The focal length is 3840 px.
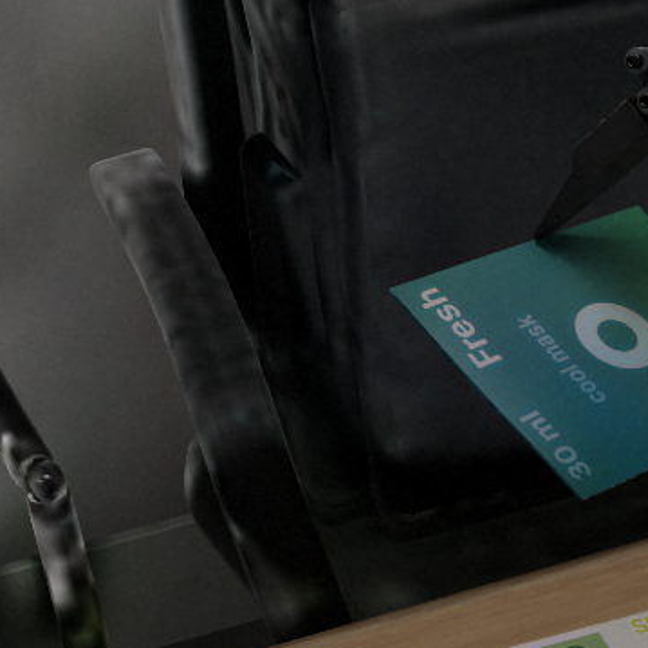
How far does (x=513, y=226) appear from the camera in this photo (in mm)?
2273

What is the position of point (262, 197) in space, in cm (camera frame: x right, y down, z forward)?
(-3.6, -7.5, 227.6)

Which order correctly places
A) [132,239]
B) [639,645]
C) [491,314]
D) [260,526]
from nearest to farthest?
[491,314], [639,645], [260,526], [132,239]

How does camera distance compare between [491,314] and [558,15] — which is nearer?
[491,314]

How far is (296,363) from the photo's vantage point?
89.82 inches

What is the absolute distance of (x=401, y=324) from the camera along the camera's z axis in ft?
7.396

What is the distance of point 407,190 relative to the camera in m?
2.242

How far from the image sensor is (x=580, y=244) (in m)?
1.265

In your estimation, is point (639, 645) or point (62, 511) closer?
point (639, 645)

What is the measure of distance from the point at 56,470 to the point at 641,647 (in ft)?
2.069

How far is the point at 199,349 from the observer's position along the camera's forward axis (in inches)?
83.50

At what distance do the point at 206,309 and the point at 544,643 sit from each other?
55.1 cm

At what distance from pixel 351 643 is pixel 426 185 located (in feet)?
2.074

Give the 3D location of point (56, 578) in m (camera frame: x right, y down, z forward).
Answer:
(-0.154, 0.146, 2.212)

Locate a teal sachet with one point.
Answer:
(629,383)

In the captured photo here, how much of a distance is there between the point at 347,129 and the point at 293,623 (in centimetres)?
30.6

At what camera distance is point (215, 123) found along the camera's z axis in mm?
2298

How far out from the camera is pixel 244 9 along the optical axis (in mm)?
2304
